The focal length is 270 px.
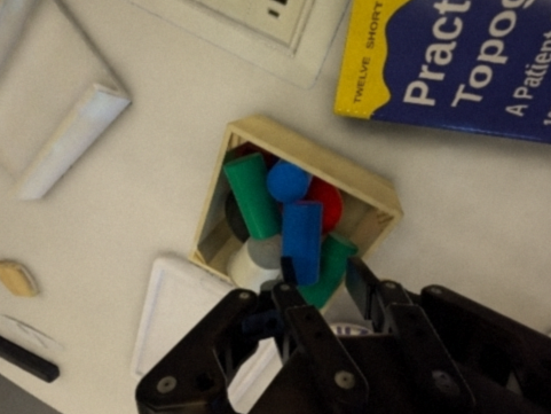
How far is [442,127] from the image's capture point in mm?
168

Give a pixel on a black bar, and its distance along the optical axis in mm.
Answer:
[26,360], 569 mm

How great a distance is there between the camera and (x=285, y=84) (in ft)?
0.727

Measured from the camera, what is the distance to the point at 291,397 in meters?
0.068

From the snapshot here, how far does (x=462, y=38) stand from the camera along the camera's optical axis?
148mm

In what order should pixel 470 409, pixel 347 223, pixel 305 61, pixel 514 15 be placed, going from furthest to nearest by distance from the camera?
pixel 347 223 → pixel 305 61 → pixel 514 15 → pixel 470 409

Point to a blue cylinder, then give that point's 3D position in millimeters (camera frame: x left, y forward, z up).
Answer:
(305, 221), at (-21, 183, -11)

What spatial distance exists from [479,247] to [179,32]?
31.3cm

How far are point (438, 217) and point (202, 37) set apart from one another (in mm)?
246

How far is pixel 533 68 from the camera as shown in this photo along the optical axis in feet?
0.473

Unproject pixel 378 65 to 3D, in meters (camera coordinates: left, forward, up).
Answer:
(-0.061, 0.162, 0.082)

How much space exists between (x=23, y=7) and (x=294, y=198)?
0.923ft

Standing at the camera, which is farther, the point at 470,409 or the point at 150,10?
the point at 150,10

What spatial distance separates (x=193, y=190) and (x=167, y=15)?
149 mm

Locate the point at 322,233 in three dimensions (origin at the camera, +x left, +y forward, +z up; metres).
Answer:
(-0.039, 0.217, -0.022)

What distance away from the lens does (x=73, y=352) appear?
532 mm

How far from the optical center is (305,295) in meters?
0.216

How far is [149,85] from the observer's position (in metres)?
0.253

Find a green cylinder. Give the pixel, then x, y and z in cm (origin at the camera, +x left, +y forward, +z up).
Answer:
[246,190], at (2.0, 18.9, 1.0)

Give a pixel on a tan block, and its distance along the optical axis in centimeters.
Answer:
[22,278], 43.7 centimeters

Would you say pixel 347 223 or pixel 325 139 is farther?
pixel 347 223
